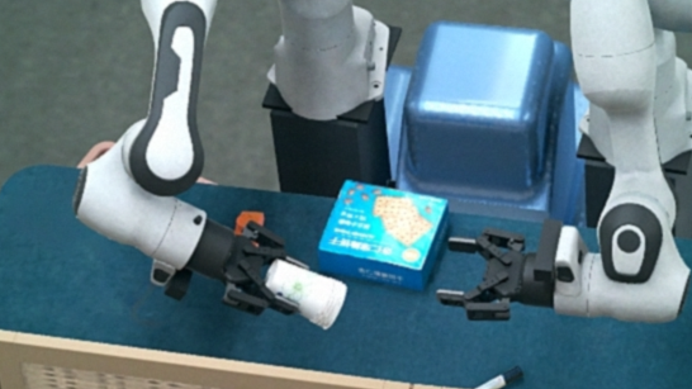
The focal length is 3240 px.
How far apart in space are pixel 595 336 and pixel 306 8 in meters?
0.661

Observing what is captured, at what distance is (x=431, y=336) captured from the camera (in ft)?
15.465

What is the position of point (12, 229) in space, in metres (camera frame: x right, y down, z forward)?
(-0.506, 0.054, 4.908)

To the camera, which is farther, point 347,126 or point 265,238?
point 347,126

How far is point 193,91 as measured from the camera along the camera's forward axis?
14.237ft

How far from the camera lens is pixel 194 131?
433.8cm

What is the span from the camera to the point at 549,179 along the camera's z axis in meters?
5.064

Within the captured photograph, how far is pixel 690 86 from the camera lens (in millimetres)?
4983

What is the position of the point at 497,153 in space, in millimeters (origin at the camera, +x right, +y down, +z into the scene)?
(234, -63, 5005)

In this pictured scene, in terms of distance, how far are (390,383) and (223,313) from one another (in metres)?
1.339

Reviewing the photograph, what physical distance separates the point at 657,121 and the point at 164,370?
151.3 cm

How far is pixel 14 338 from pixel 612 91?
1.087 metres

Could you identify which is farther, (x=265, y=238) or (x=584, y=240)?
(x=584, y=240)

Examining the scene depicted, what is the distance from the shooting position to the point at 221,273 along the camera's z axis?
4.442 meters

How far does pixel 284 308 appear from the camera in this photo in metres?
4.462

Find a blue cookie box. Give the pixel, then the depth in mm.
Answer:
(370, 238), 4775 mm

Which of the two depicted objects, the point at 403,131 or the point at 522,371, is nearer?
the point at 522,371

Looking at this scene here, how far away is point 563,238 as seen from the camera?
14.386 feet
